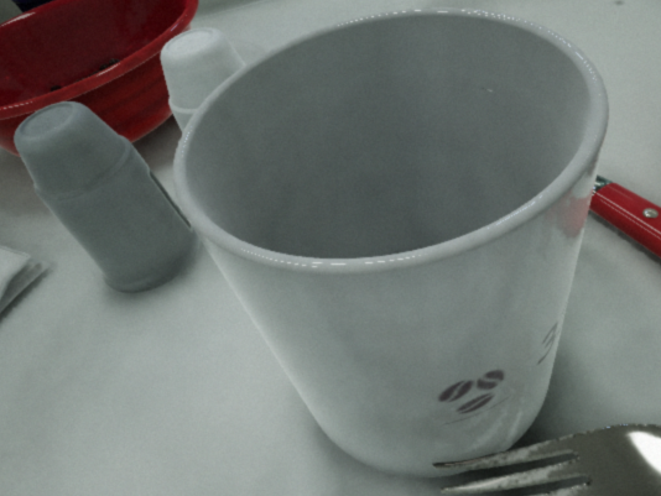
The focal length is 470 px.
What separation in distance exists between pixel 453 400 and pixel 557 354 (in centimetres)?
6.9

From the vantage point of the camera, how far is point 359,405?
0.327 feet

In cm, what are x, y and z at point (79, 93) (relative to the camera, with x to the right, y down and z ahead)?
(-11.8, -7.3, 23.1)

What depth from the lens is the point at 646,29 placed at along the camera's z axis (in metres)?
0.250

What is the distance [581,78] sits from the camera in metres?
0.083

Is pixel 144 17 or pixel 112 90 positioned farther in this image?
pixel 144 17

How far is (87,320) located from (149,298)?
0.089 ft

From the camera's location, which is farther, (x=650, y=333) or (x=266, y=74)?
(x=650, y=333)

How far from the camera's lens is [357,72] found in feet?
0.407

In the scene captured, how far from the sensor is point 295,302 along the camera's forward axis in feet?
0.245

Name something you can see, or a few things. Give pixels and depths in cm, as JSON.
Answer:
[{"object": "grey pepper shaker", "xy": [105, 172], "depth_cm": 17.4}, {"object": "white mug", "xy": [380, 272], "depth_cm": 6.4}]

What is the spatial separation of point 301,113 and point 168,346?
108 millimetres

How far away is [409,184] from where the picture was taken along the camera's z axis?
0.496ft

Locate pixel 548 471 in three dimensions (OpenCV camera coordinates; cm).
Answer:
(5.8, 5.9, 12.1)

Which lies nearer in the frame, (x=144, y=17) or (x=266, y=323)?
(x=266, y=323)

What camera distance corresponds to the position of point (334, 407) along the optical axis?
0.108m

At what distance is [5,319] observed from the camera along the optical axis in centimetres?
21.6

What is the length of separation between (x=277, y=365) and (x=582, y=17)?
26.3cm
